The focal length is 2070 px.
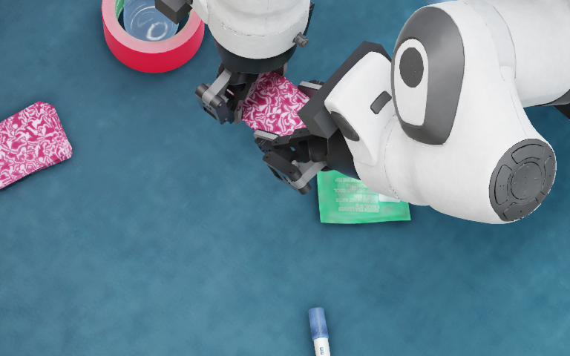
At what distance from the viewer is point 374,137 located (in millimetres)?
1725

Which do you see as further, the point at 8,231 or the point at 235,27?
the point at 8,231

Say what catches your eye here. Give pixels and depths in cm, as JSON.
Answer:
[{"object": "red tape roll", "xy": [148, 51], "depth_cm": 201.3}]

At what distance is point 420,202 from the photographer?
1733 mm

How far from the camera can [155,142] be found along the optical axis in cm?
202.9

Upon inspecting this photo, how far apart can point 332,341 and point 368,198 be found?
0.147 metres

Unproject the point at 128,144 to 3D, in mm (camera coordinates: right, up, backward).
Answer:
(-153, 32, -2027)

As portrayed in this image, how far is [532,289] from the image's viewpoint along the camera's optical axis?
1.989 metres

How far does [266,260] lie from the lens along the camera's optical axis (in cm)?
199.0

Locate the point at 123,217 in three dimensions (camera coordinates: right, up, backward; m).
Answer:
(-0.156, -0.038, -2.000)

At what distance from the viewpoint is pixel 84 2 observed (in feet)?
6.827

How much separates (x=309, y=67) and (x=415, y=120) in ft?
1.369

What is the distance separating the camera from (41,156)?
200.9 cm

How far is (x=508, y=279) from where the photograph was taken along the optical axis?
199.2 cm

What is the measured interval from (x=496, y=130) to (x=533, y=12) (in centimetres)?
11.3

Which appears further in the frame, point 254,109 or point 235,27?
point 254,109

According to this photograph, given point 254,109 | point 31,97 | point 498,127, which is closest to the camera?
point 498,127

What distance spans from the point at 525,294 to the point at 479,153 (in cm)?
38.9
